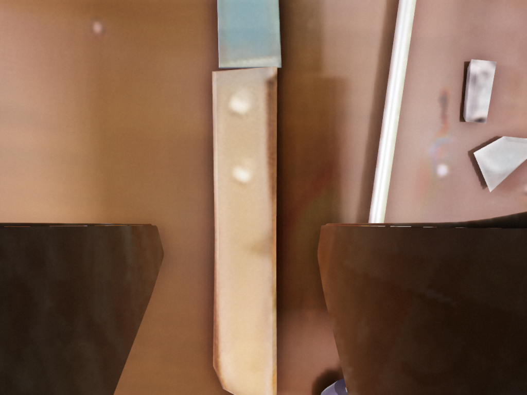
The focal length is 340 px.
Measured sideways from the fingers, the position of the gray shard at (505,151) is 8.4 centimeters right.
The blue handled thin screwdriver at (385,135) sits 5.3 centimeters from the gripper's fingertips.
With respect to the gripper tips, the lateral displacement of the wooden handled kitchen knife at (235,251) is 0.2 centimeters left.
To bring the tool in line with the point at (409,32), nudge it right.
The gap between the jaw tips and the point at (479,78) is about 8.8 centimeters.
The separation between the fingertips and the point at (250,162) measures 2.4 centimeters.
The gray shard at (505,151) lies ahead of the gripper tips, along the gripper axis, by 2.7 centimeters.
